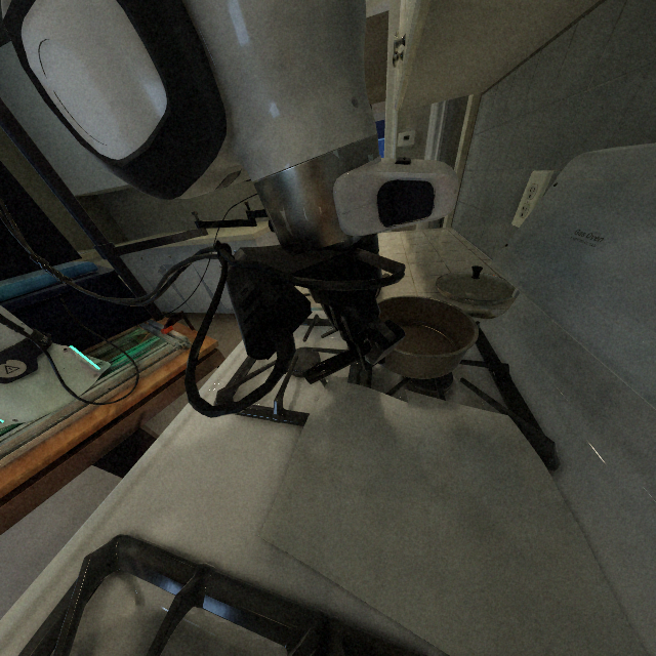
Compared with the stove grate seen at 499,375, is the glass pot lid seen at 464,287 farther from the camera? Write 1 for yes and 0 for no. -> 1
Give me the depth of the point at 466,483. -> Around 20.6 centimetres
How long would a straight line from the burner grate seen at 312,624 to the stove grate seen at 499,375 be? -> Around 35.9 centimetres
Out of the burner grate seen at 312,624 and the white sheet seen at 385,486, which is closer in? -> The burner grate
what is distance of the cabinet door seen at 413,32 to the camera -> Around 34.3 centimetres
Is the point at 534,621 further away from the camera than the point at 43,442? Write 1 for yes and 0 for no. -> 0
